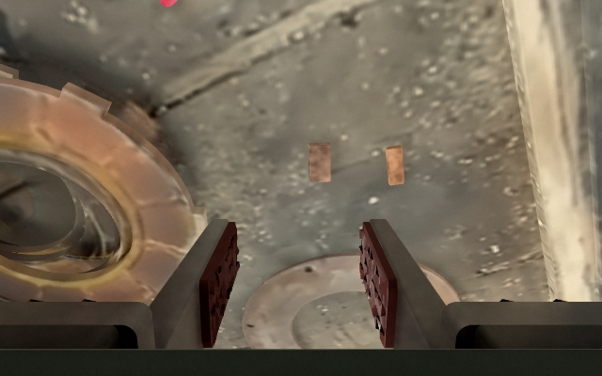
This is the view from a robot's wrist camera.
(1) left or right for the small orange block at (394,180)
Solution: right
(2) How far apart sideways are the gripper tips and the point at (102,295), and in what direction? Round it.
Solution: left by 7 cm
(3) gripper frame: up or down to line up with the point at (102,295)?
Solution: down
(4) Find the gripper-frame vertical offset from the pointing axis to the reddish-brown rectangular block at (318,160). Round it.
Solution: up by 2 cm
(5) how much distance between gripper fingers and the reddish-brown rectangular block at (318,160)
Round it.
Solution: 3 cm
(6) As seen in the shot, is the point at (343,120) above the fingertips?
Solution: yes
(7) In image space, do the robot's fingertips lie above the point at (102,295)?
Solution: yes
